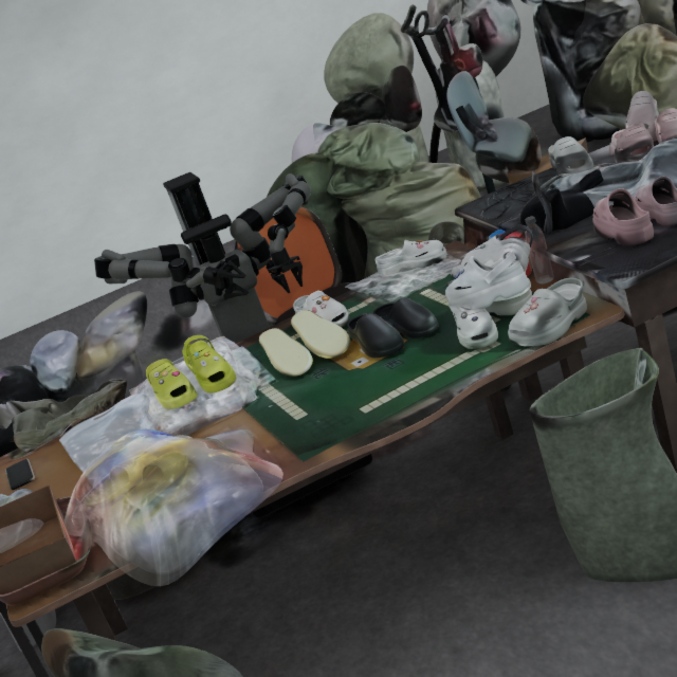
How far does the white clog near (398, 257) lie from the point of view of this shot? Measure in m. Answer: About 3.85 metres.
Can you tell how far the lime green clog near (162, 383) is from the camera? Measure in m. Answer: Its depth is about 3.32 metres.
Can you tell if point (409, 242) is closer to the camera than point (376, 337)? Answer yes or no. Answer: no
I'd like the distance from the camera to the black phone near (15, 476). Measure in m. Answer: 3.37 metres or so.
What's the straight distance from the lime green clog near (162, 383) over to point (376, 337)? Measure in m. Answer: 0.67 metres or so.
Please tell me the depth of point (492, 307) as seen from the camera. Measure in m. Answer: Looks like 3.33 metres.
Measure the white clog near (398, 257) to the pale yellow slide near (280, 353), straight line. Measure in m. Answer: ~0.66 metres
